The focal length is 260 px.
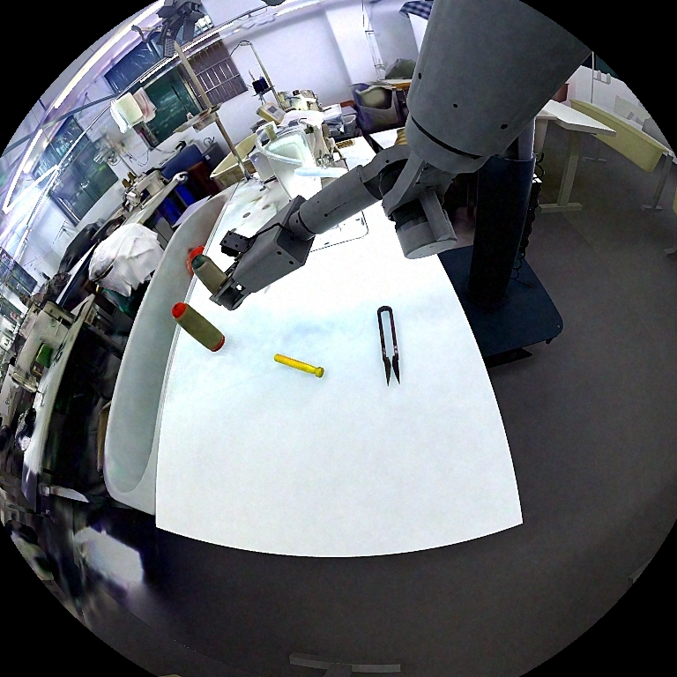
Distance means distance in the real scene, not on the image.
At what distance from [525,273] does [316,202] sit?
3.417 feet

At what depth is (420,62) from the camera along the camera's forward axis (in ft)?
0.20

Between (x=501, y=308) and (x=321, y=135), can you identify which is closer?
(x=321, y=135)

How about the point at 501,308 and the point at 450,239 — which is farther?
the point at 501,308

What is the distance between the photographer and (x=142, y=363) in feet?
2.18

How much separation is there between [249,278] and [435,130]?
258mm

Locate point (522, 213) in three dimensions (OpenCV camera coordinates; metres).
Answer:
(0.487, -0.330, 0.527)

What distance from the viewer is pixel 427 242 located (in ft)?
0.57

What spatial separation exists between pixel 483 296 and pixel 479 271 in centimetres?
11.6

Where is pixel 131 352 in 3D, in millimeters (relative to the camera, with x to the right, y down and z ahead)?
(-638, 42, 642)

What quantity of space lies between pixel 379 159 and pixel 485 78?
14.7 cm

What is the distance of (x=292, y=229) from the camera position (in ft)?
0.86

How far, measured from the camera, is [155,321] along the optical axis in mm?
751

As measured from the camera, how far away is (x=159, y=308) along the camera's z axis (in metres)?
0.78

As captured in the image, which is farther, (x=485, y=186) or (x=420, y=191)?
(x=485, y=186)

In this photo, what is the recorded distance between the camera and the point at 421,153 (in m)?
0.11

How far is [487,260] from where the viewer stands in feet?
2.31
